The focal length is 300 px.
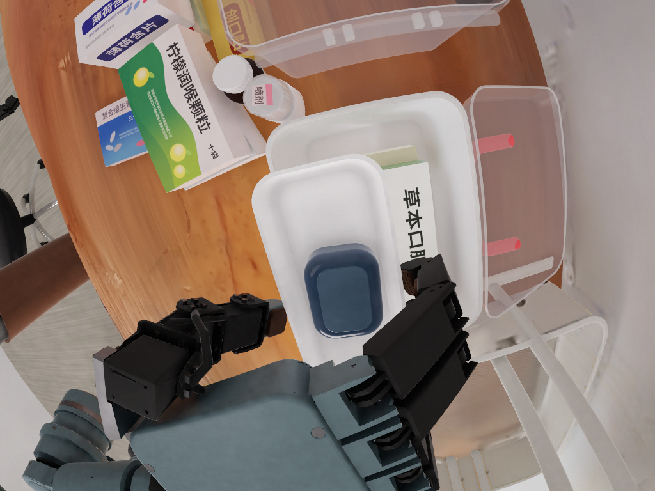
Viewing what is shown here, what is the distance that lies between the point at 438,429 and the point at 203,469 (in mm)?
456

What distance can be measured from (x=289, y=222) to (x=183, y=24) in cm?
24.5

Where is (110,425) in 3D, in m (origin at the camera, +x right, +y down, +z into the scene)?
(-0.086, 0.071, 0.083)

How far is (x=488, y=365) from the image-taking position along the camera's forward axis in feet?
1.18

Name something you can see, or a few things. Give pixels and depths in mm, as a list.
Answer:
- small dark blue case (339, 300): 188 mm

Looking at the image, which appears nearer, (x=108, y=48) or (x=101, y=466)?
(x=101, y=466)

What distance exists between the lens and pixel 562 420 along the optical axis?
0.32m

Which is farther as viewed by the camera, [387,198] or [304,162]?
[304,162]

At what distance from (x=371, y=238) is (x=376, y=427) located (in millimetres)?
127

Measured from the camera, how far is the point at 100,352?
0.08 metres

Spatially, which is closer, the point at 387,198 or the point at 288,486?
the point at 288,486

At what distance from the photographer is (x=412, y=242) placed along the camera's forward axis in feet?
0.90

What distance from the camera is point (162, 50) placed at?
202 millimetres

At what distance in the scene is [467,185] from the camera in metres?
0.23

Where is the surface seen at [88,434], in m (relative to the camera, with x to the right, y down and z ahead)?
(-0.199, 0.157, 0.160)

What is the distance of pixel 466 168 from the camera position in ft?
0.74

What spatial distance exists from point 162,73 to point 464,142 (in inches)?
10.47

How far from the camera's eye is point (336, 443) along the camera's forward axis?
91mm
